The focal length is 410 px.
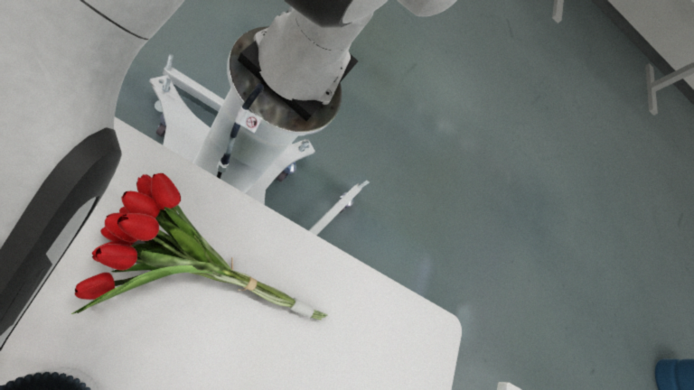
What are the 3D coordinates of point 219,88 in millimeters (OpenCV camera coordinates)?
(-494, -413, 1583)

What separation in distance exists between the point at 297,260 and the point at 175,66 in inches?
45.48

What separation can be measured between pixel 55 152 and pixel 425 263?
1.722 metres

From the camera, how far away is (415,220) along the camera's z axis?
1861mm

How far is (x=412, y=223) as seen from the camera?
1847mm

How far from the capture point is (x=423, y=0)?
0.521 m

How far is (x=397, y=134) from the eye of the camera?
1.984 meters

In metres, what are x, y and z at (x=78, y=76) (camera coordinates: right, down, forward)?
(-0.119, -0.053, 0.182)

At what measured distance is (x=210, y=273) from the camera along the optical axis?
576mm

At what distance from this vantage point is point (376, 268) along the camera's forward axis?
1.672 metres

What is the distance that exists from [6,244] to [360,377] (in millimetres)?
596

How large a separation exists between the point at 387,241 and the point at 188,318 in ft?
4.023

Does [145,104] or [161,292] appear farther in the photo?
[145,104]

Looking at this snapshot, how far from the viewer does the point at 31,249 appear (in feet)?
0.638

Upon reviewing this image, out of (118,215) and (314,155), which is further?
(314,155)

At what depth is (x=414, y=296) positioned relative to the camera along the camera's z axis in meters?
0.792

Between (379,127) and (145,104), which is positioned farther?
(379,127)
